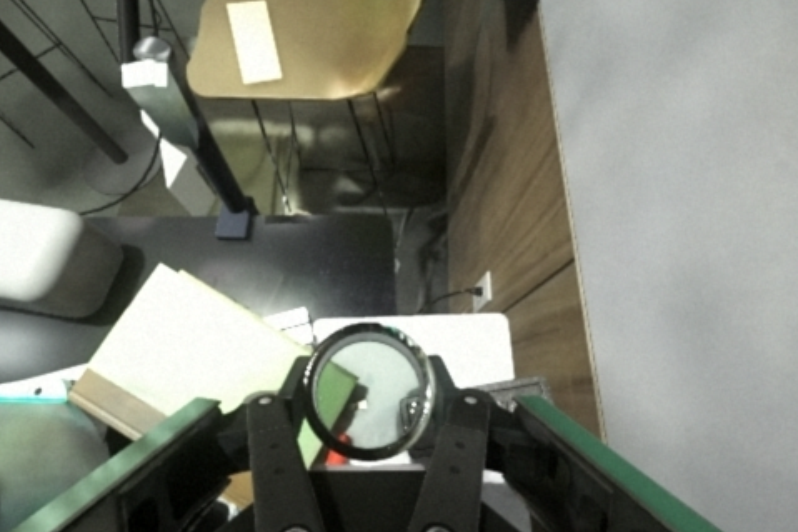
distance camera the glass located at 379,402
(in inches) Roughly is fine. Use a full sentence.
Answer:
The glass located at 379,402 sits 8 inches from the camera.
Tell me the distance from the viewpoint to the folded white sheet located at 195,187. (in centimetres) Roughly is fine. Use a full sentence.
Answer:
The folded white sheet located at 195,187 is at a depth of 142 centimetres.
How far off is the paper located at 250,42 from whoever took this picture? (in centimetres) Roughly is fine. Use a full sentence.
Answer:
Looking through the camera, the paper located at 250,42 is about 81 centimetres away.
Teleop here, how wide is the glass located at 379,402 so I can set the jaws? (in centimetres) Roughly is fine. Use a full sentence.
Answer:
The physical width of the glass located at 379,402 comes out to 5 centimetres.
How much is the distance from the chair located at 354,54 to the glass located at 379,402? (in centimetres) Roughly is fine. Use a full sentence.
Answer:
The estimated distance from the glass located at 379,402 to the chair located at 354,54 is 90 centimetres.
